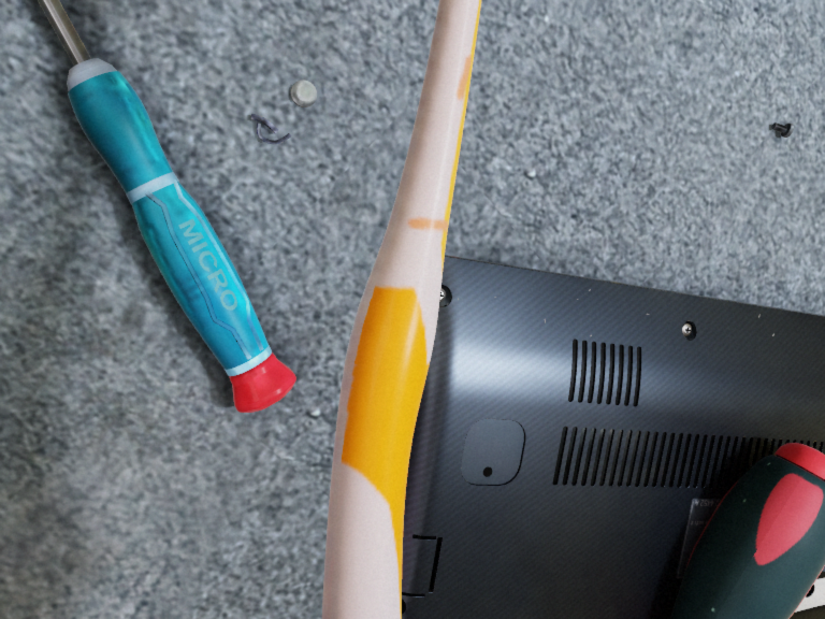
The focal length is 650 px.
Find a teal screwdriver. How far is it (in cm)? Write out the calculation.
Location: (202, 291)
Endpoints: (135, 213), (183, 187)
Size in pixels = sqrt((183 - 135)^2 + (213 - 187)^2) = 55 px
Actual size: about 1.2 cm
Depth = focal length * actual size / size in pixels = 650 * 1.2 / 55 = 14.2 cm
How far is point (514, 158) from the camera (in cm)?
18.1
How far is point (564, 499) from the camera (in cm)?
17.9
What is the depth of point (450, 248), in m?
0.18
